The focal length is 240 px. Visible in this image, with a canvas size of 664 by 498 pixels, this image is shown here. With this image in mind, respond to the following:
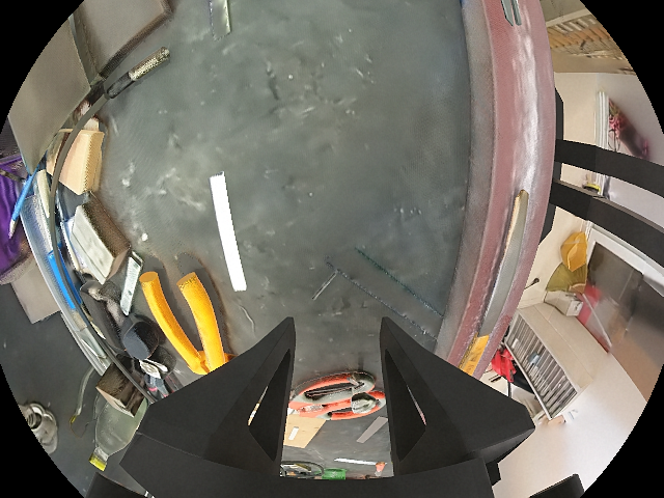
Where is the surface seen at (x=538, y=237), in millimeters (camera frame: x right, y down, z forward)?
(135, -8, 117)

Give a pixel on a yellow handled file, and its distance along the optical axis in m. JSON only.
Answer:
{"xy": [476, 348], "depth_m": 0.149}

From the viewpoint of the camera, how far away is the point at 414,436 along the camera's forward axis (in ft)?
0.23

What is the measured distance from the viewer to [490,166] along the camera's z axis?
105 mm

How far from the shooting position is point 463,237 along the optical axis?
14.4 cm

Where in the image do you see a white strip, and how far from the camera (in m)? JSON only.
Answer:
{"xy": [238, 280], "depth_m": 0.160}

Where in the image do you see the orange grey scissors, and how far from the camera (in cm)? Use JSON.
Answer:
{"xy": [309, 408], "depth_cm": 23.2}

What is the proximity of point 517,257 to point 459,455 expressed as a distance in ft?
0.42

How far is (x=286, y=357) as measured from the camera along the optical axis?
3.71 inches

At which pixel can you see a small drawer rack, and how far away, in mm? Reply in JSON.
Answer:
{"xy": [546, 366], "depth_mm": 804}

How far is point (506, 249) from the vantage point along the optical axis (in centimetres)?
11.4

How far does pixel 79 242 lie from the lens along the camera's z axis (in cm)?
12.7

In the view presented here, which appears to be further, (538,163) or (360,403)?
(360,403)

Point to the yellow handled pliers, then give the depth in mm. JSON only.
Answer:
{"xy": [199, 305], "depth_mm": 147}

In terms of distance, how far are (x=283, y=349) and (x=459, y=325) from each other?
0.414 feet

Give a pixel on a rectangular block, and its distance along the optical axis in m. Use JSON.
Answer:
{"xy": [86, 234], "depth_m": 0.123}

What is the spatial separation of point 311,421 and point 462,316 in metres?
0.23

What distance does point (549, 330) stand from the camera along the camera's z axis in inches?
35.22

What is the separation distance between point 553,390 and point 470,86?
145.0 centimetres

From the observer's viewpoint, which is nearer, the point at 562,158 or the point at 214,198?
the point at 214,198

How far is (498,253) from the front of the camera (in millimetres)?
123

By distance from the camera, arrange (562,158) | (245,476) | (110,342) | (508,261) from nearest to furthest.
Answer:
(245,476)
(508,261)
(110,342)
(562,158)

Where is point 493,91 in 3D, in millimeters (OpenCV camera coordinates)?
(82, -80, 86)
